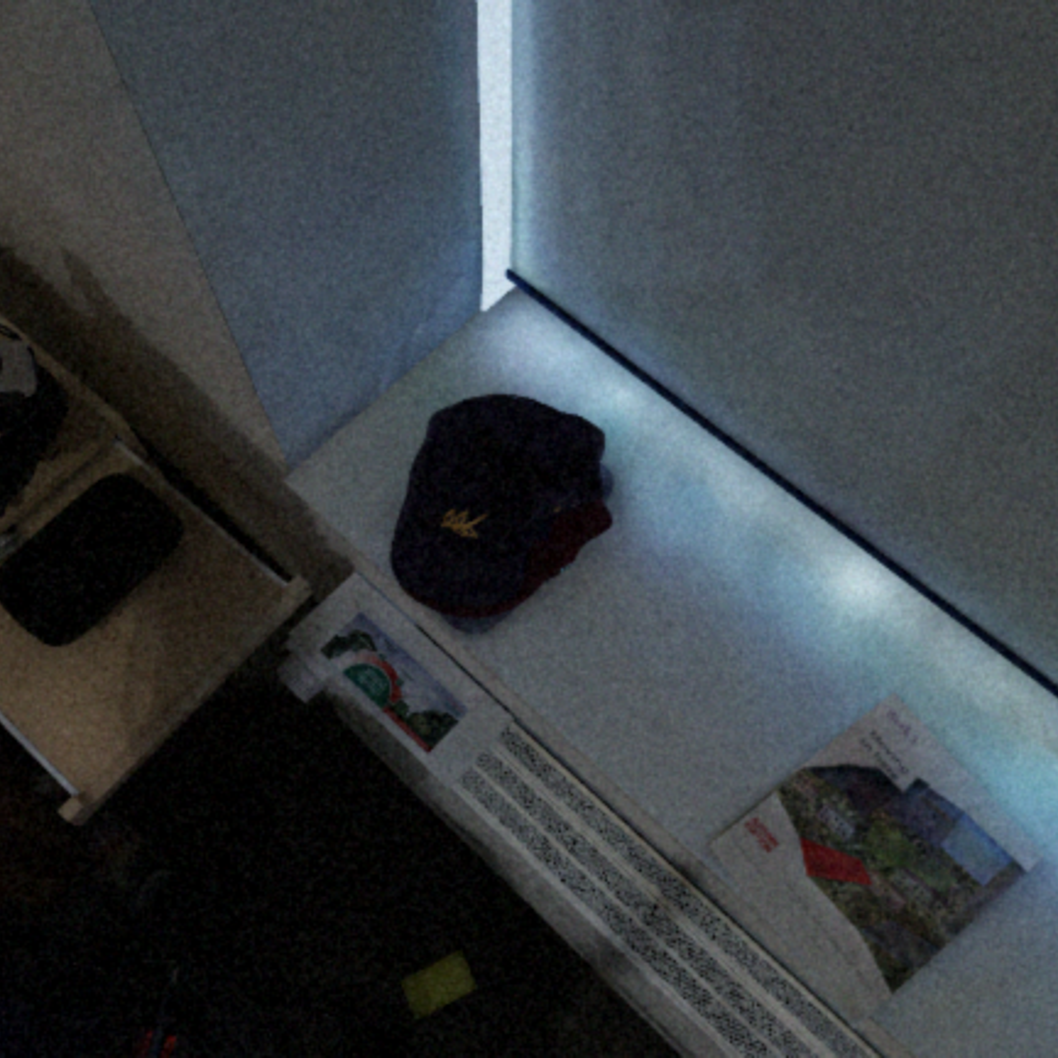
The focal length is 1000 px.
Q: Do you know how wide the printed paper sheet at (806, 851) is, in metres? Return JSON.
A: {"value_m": 0.276}
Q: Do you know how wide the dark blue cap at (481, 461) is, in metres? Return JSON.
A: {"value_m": 0.174}
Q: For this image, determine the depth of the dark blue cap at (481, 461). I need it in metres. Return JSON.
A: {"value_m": 1.096}
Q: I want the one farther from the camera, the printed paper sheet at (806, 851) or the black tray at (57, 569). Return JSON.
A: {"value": "black tray"}
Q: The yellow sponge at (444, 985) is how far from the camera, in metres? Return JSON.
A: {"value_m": 1.686}
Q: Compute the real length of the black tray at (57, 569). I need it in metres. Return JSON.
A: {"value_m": 0.225}
